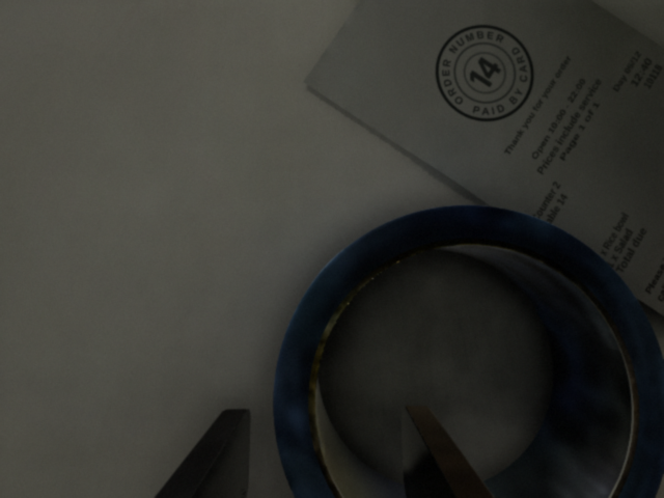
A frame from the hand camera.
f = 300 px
Operator: Horizontally speaking, is the point at 198,275 right of the tool tip? Yes or no?
Robot: No
Operator: Does the point at 70,316 appear on the left or right relative to the tool tip?
Robot: Left
Operator: to get to the point at 305,250, which way does the gripper go and how far on each axis
Robot: 0.7 centimeters left, 5.0 centimeters up, 1.8 centimeters forward
Operator: From the tips of the fingers, how far forward along the approach axis is the point at 198,275?
Robot: 1.8 centimeters
Operator: Project the fingertip-to-point at 70,316 vector onto the approach axis: how long is it?
Robot: 1.7 centimeters
